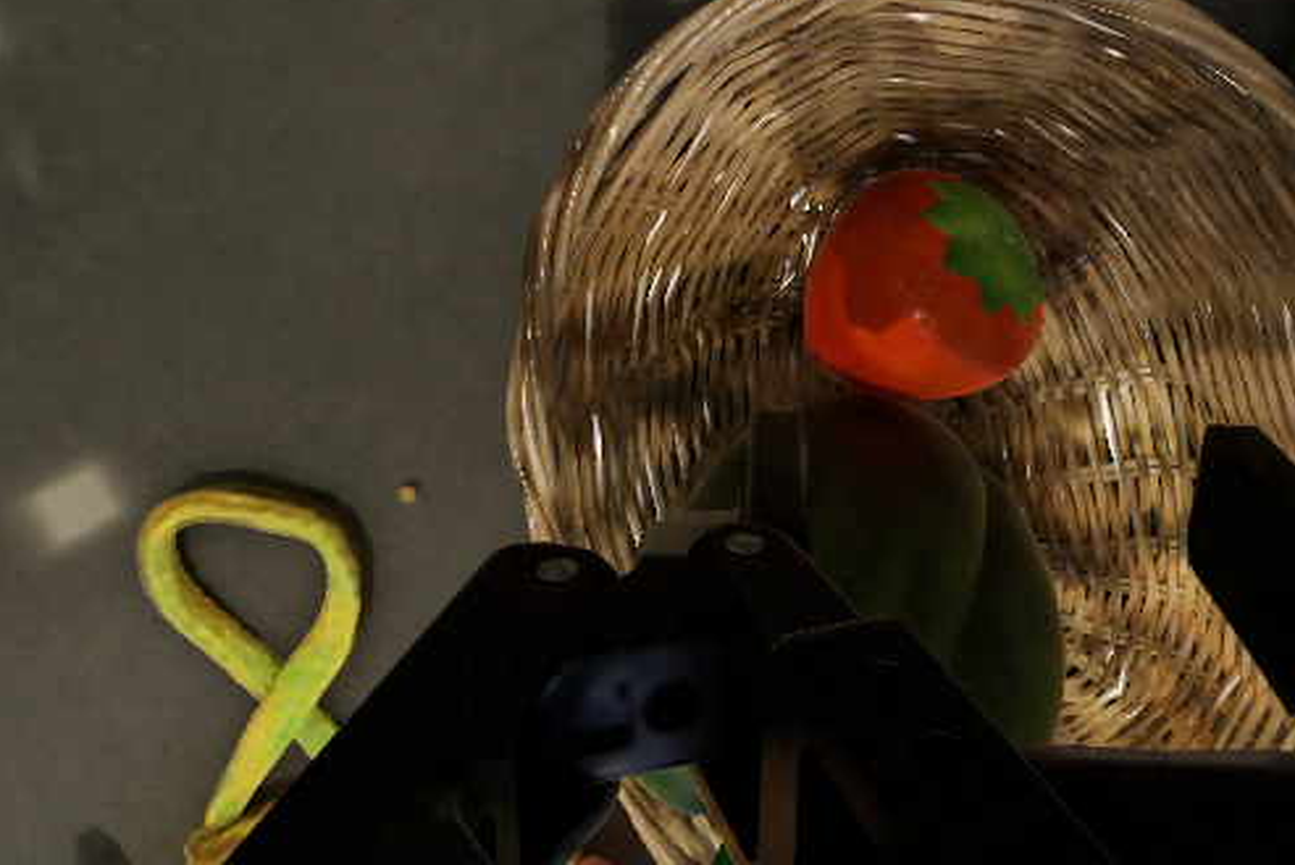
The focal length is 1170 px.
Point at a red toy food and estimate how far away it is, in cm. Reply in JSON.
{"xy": [931, 301], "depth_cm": 20.6}
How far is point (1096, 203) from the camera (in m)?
0.24
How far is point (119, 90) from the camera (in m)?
0.27
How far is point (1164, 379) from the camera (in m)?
0.25
